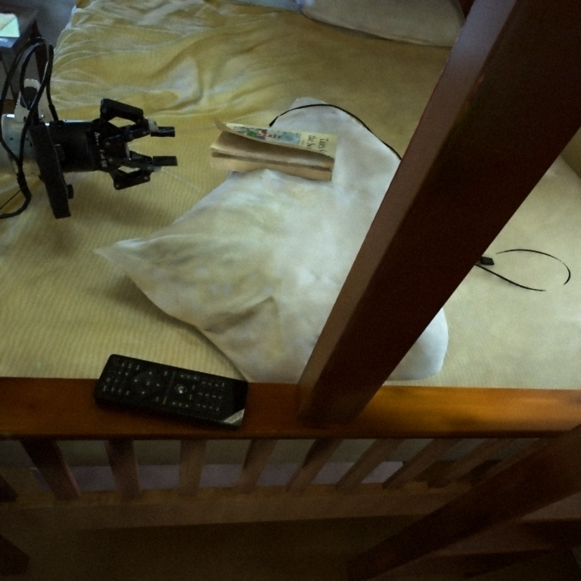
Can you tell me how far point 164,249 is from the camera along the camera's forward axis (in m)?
0.60

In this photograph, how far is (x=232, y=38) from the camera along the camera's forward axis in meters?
1.34

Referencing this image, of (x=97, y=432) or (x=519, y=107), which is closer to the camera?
(x=519, y=107)

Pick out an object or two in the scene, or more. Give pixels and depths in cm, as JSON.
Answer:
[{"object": "black remote", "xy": [215, 399], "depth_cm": 48.2}, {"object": "book", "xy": [318, 155], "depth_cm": 72.3}]

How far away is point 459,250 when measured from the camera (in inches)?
12.01

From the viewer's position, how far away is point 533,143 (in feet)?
0.79

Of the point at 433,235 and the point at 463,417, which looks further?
the point at 463,417

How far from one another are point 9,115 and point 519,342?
898 mm

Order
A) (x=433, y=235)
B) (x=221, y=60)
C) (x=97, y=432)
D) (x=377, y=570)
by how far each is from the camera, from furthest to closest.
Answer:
(x=221, y=60) → (x=377, y=570) → (x=97, y=432) → (x=433, y=235)

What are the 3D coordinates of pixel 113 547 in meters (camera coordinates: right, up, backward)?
(-0.464, -0.674, -1.155)

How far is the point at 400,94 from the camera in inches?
55.86

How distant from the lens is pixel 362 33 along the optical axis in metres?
1.76

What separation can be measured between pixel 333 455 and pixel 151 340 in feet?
1.31

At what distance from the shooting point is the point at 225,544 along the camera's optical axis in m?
1.21

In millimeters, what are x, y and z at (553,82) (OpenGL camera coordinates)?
(129, 102, -216)

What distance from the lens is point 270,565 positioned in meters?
1.20

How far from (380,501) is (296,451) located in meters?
0.22

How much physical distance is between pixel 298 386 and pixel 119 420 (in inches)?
7.75
